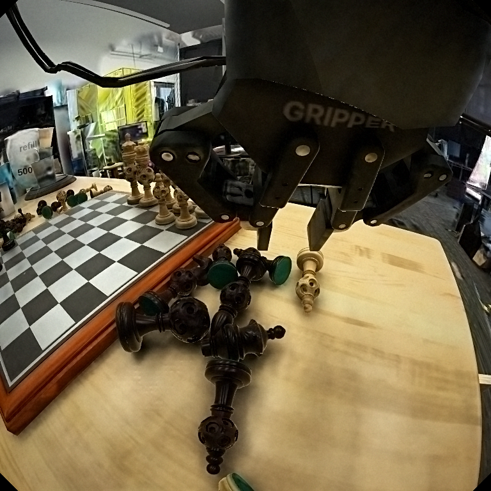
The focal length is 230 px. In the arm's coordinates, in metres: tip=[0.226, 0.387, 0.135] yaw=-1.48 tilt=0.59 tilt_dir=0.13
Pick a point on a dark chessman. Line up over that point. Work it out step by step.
Dark chessman: at (229, 300)
Spot straight below the gripper: (280, 302)
Offset right in the picture ≈ -0.043 m
Offset up in the picture ≈ -0.014 m
Picture right, in the arm's axes = (cos(yaw), sin(yaw)) = (cos(-1.48), sin(-1.48)) = (0.091, -0.996)
Picture up, in the arm's axes = (-sin(yaw), cos(yaw)) = (0.996, 0.091)
Move = offset right · picture right + offset up · picture up = -0.043 · (0.091, -0.996) + (-0.014) · (0.996, 0.091) = (-0.018, 0.042) m
New position = tip + move = (0.226, 0.387) + (-0.018, 0.042) = (0.208, 0.429) m
Length of the move = √((-0.018)² + 0.042²) = 0.046 m
Lined up before moving (within 0.02 m)? 0.046 ≥ 0.02, so no
